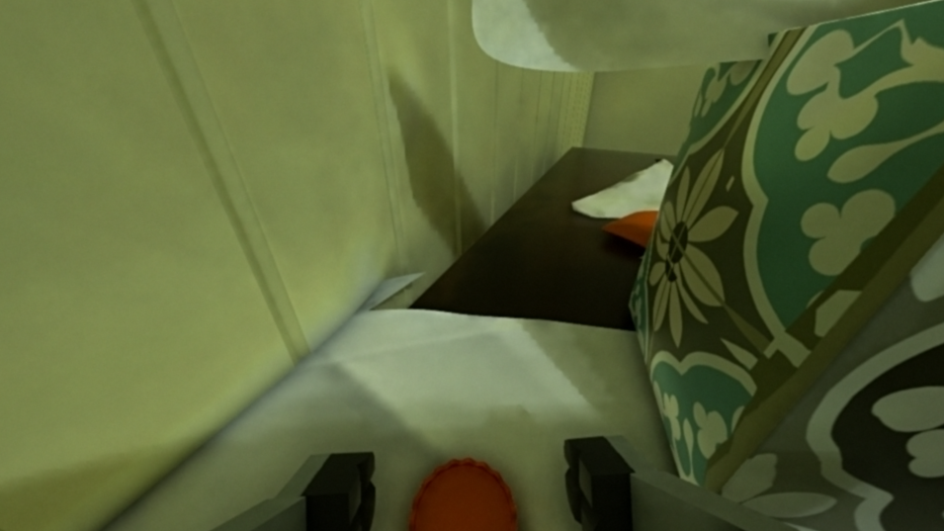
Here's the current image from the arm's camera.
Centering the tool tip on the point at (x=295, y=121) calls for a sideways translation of 6.9 cm left.
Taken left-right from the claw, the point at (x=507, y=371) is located 1.9 cm right.
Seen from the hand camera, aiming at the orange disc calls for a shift down.
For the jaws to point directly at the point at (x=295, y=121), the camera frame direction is up.
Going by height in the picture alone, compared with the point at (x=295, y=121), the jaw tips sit lower.
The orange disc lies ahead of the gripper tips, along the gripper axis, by 1.1 cm.
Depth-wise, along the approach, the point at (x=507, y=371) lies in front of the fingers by 6.3 cm.
